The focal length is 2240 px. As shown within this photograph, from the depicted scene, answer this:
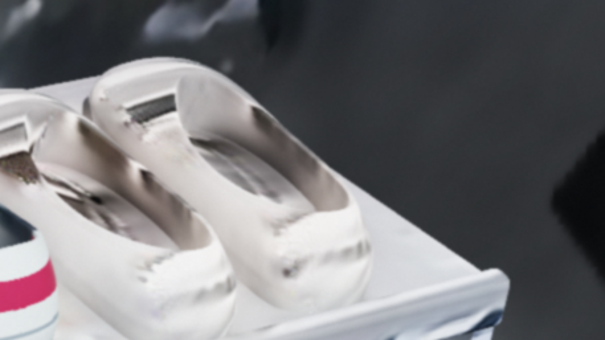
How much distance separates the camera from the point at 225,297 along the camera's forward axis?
3.726 feet

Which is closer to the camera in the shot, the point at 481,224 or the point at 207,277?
the point at 207,277

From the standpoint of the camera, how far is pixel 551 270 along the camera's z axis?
1956mm

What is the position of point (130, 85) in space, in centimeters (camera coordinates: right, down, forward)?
(-10.2, -5.0, 132.7)

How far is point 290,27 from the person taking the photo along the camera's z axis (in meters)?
1.626

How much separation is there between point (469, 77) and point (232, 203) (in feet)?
1.930

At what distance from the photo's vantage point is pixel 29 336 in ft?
3.640

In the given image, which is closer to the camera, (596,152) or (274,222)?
(274,222)

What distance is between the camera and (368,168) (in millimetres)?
1756

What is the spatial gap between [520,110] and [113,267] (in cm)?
73.4

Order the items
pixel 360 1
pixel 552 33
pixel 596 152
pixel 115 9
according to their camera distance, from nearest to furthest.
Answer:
pixel 115 9 < pixel 360 1 < pixel 552 33 < pixel 596 152

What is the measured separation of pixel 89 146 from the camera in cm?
126.1

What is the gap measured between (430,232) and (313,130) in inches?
7.47

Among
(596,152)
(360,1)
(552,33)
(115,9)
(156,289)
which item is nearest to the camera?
(156,289)

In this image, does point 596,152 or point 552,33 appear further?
point 596,152

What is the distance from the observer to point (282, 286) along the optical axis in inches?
46.24

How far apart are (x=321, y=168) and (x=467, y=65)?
0.530 metres

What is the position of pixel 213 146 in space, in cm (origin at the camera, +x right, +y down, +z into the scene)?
(-5.2, -1.4, 131.9)

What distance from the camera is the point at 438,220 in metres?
1.837

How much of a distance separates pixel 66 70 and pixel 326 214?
421mm

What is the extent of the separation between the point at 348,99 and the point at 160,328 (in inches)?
23.56

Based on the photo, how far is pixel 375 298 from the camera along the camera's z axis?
1203 millimetres

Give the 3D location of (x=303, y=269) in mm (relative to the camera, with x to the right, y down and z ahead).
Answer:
(1, 52, 1168)
